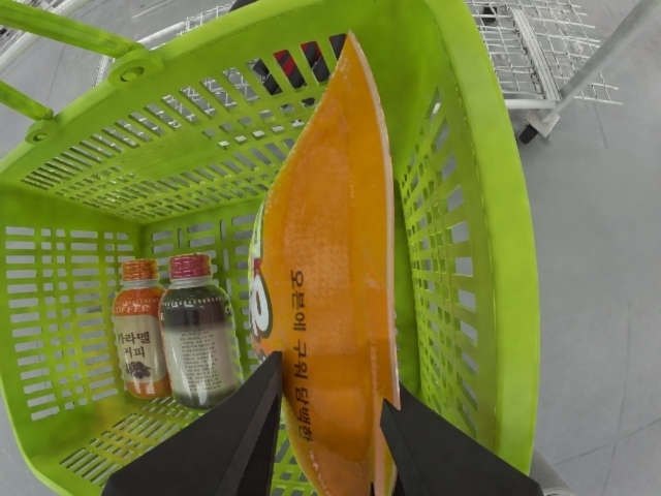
**Question:** How far forward must the end effector still travel before its fingertips come level with the snack rack at column 630, row 29? (Unit: cm) Digits only.
**Answer:** 14

**Question:** How far forward must the end effector still travel before its fingertips come level with the green basket at column 401, row 40? (Unit: cm) Digits only.
**Answer:** 5

**Question:** How far forward must the end effector still travel before its fingertips come level with the red topped container at column 207, row 346? (Unit: cm) Digits only.
**Answer:** 10

**Question:** lateral/vertical alignment correction for the green basket at column 401, row 40
(Unit: cm)
**Answer:** right: 3; up: 11

**Question:** Quick one: lateral offset from the jaws to the snack rack at column 630, row 29? (Unit: cm)
**Answer:** right: 27

**Question:** gripper has to go right for the red topped container at column 207, row 346? Write 1 for yes and 0 for no.
**Answer:** 0

